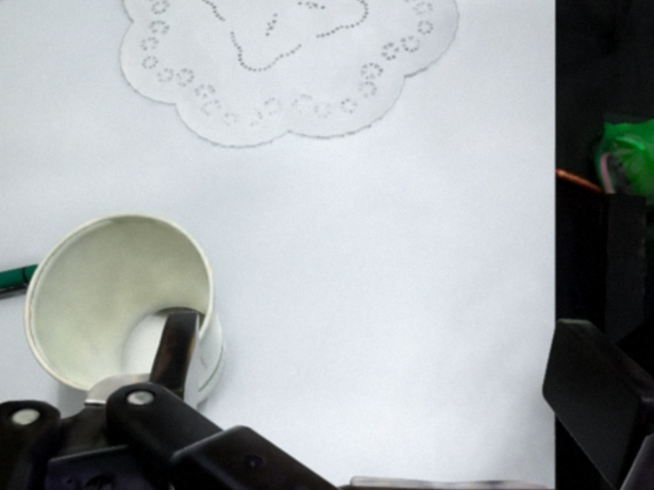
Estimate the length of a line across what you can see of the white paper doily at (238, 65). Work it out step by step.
Real size ≈ 22.1 cm
Edge pixels: (120, 65), (429, 65)
Apparent size = 429 - 120 = 309 px
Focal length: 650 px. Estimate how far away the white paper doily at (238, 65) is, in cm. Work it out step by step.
Distance from the camera = focal length · real size / apparent size = 650 · 22.1 / 309 = 46.5 cm
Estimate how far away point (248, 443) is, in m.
0.10
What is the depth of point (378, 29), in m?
0.46
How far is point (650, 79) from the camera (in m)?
1.22
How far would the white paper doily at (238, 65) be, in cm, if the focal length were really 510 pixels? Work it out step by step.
Distance from the camera = focal length · real size / apparent size = 510 · 22.1 / 309 = 36.5 cm
